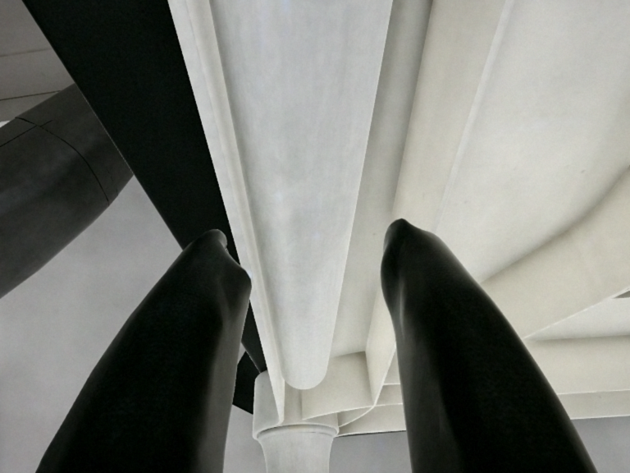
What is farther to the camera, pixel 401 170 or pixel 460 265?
pixel 401 170

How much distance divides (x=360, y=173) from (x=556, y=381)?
0.23 metres

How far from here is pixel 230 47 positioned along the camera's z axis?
8.3 centimetres

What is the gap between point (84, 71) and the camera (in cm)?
12.4

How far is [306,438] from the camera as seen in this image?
285 millimetres

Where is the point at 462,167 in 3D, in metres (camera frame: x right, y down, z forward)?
(0.052, -0.024, 0.158)

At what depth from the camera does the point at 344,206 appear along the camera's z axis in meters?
0.12

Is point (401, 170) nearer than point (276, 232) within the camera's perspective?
No

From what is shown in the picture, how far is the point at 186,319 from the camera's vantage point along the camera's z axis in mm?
62

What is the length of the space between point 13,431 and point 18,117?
1.293 ft

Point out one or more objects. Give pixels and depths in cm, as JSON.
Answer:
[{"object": "white table leg", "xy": [317, 147], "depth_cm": 9.8}]

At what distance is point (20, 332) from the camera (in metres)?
0.64

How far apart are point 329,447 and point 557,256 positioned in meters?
0.19

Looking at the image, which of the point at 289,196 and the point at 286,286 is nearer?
the point at 289,196

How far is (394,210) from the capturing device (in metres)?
0.17

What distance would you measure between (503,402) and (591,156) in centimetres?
13.7

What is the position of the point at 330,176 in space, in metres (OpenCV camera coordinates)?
(0.004, -0.014, 0.107)

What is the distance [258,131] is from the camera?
0.10 metres
